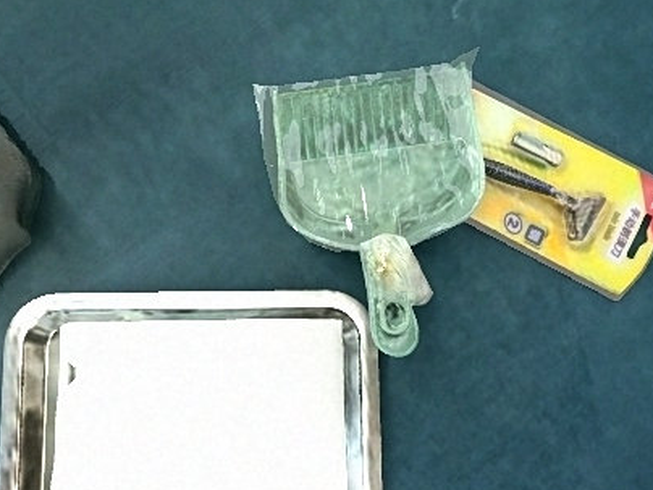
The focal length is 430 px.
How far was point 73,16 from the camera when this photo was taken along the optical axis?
0.34 m

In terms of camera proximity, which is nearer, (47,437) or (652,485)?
(47,437)

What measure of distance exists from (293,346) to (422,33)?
265 millimetres

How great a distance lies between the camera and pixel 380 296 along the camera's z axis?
271 millimetres

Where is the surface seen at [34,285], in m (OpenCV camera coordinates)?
(-0.215, 0.031, 0.301)

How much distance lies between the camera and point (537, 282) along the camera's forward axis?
33.3cm

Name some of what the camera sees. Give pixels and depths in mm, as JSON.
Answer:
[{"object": "green dustpan", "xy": [388, 144], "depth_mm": 305}, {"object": "steel tray", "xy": [36, 455], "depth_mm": 277}, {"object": "white paper sheet", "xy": [128, 408], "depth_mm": 288}, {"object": "yellow razor package", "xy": [581, 199], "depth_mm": 332}]

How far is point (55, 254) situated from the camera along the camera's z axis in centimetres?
30.6

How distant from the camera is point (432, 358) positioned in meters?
0.32

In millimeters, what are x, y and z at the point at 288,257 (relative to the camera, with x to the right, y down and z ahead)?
(-29, 11, 320)

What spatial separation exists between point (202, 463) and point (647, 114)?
0.43 m

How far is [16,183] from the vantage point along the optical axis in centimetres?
27.6

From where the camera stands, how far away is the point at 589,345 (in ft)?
1.08

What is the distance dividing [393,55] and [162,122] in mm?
187

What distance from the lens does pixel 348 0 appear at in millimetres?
357

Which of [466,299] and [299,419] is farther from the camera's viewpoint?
[466,299]

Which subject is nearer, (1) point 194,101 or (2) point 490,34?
(1) point 194,101

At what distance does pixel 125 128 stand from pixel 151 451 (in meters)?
0.24
